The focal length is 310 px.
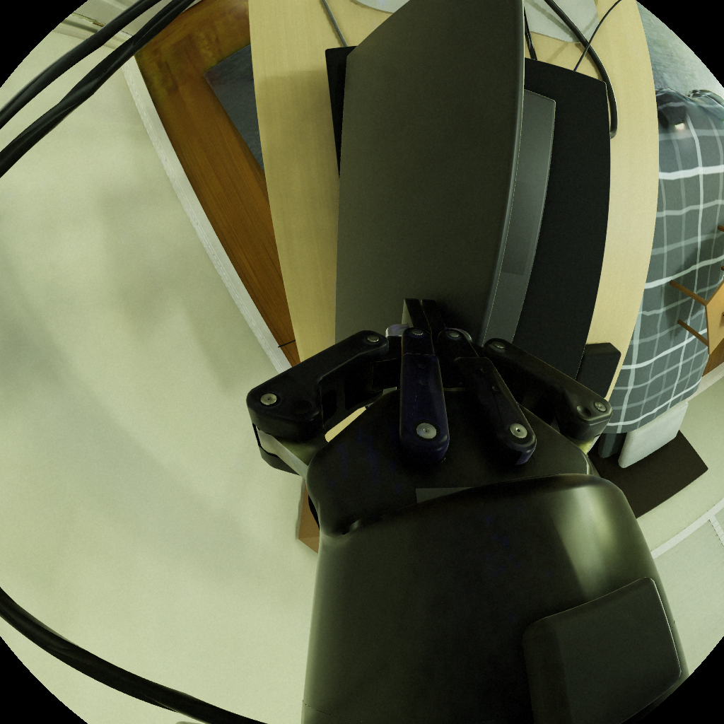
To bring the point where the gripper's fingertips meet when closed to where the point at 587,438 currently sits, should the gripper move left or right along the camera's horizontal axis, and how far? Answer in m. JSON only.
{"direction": "right", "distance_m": 0.049}

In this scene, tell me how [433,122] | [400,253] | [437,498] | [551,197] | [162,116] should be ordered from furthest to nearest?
[162,116] → [551,197] → [400,253] → [433,122] → [437,498]

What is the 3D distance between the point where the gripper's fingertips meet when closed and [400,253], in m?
0.05

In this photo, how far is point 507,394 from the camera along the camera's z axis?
0.280ft

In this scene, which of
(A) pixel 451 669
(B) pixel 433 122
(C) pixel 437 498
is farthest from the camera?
(B) pixel 433 122

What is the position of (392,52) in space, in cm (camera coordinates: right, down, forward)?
(2.1, -21.1, 13.8)

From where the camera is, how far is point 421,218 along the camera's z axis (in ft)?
0.53

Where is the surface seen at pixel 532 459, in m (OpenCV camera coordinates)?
(0.047, 0.027, 0.075)

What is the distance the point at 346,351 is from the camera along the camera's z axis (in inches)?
4.32

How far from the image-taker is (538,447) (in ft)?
0.26

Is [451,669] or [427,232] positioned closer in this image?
[451,669]

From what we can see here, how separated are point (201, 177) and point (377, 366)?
1432mm

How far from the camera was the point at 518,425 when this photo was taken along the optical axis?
75mm

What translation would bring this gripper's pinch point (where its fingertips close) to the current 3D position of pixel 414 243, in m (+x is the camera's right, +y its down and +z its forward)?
(0.001, -0.044, 0.005)

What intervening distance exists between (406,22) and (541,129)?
0.703 ft

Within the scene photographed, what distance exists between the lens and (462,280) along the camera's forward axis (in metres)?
0.14

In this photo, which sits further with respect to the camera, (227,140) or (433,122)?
(227,140)

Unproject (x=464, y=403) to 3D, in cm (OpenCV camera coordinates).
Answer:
(3.2, 1.3, 9.3)

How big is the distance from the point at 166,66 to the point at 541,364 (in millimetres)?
1734

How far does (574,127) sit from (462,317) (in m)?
0.35

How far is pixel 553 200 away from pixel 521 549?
40.3 cm

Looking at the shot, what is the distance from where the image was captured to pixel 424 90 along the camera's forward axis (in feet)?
0.41

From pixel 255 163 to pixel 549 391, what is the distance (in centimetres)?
136.7

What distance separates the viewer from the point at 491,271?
4.70 inches

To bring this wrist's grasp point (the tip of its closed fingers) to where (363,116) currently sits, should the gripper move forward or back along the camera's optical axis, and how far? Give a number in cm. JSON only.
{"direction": "forward", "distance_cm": 3.3}

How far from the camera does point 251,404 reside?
8.5 cm

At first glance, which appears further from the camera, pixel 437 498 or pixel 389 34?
pixel 389 34
